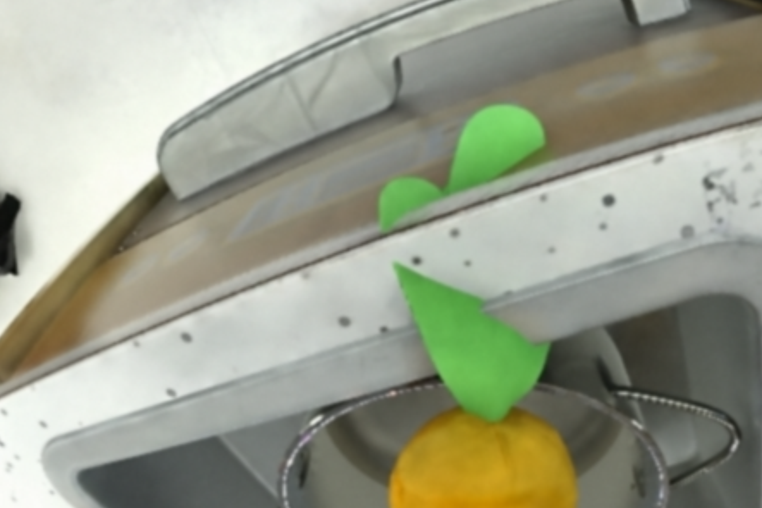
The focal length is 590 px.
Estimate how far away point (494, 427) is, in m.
0.127
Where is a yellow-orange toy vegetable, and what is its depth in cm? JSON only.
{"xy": [484, 498], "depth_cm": 11.9}
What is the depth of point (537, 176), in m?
0.116
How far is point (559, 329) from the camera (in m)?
0.129
